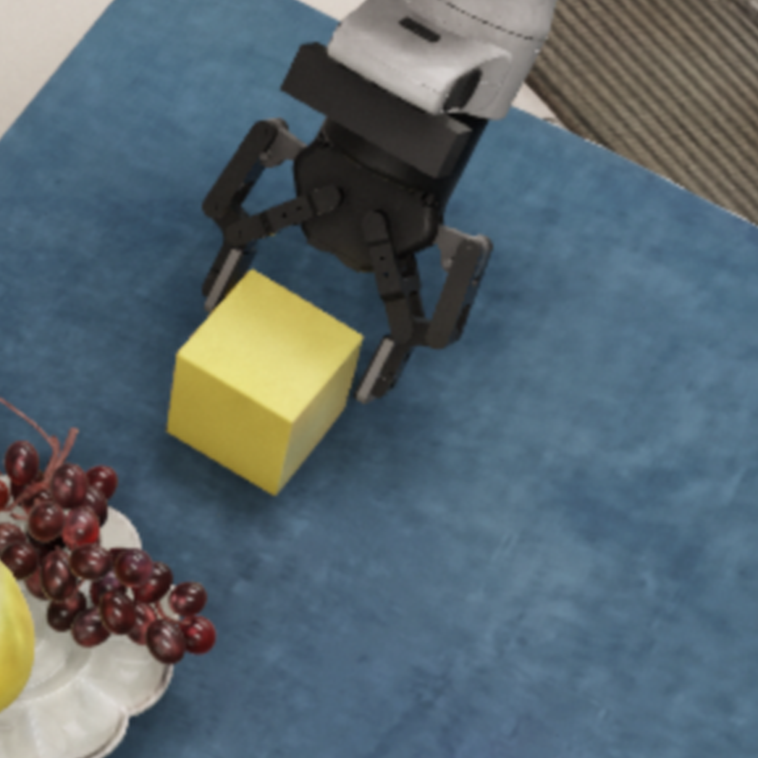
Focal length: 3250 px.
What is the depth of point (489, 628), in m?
1.655
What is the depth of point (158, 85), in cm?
183.4
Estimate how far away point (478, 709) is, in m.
1.627
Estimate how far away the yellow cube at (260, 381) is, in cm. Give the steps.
Actual span ≈ 9.6 cm
Edge pixels: (214, 458), (308, 301)
Apparent span = √((308 − 214)² + (458 − 301)²) = 183 px
Depth = focal length × actual span ÷ apparent span = 3250 × 9.6 ÷ 183 = 170.5 cm
